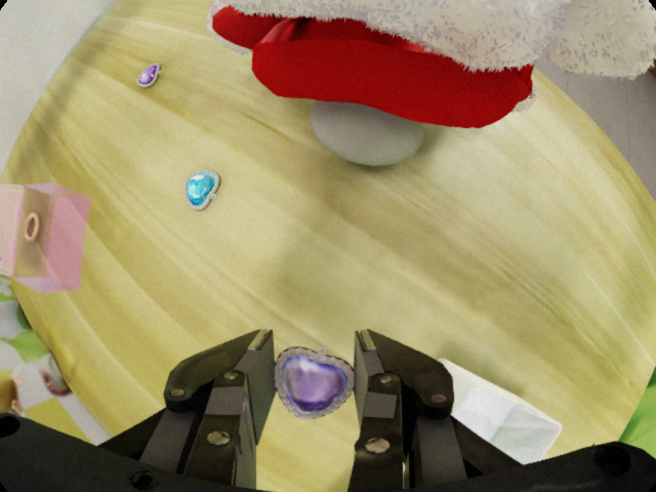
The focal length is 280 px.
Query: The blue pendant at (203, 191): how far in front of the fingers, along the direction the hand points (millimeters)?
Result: 92
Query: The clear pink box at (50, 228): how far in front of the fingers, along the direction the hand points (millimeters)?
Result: 54
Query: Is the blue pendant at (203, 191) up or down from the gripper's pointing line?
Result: up
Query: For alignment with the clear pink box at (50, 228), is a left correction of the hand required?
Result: Yes.
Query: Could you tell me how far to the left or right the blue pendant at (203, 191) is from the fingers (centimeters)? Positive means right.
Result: -8.9
